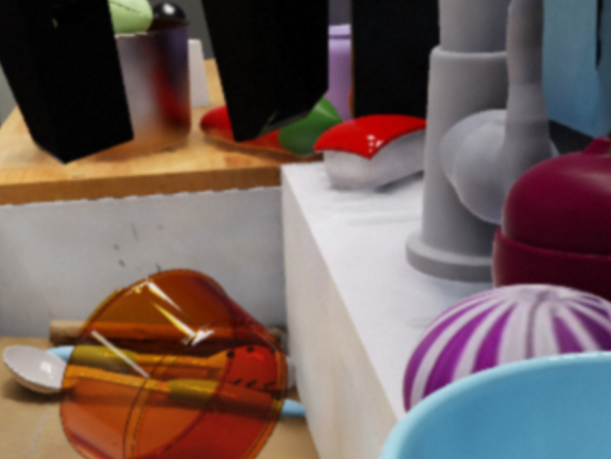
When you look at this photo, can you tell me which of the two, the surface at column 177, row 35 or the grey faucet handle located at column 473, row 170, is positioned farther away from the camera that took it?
the surface at column 177, row 35
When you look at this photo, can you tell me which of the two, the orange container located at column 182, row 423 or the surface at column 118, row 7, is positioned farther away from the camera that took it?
the surface at column 118, row 7
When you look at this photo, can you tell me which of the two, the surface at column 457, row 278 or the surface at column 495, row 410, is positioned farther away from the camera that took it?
the surface at column 457, row 278
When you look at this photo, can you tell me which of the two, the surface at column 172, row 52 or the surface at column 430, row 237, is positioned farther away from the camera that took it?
the surface at column 172, row 52
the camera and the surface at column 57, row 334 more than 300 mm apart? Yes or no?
yes
